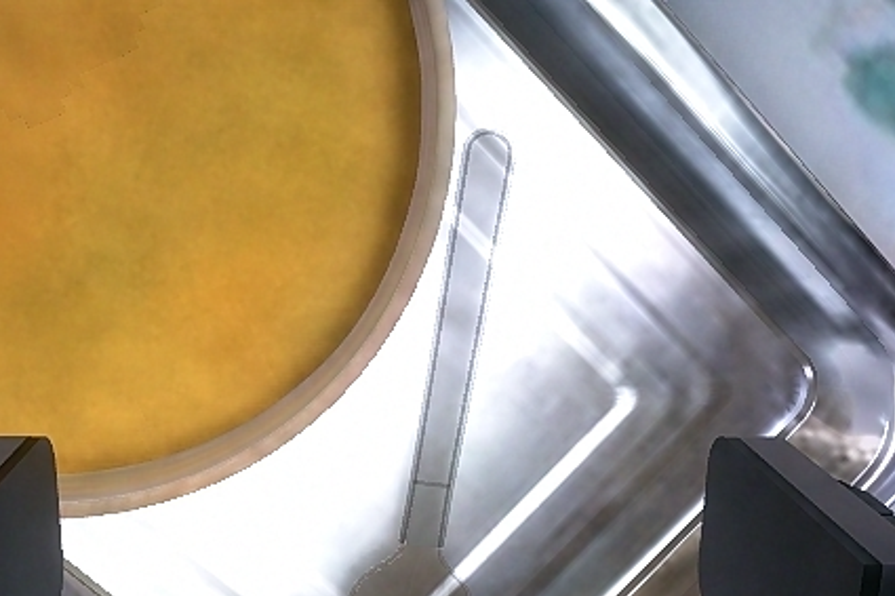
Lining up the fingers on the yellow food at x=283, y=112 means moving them 1 cm to the left and 5 cm up.
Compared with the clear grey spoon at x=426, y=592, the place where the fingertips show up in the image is higher.
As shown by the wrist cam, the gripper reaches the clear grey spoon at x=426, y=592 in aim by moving down.
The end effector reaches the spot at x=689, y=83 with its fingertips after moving 6 cm to the right, 5 cm up and 8 cm forward.
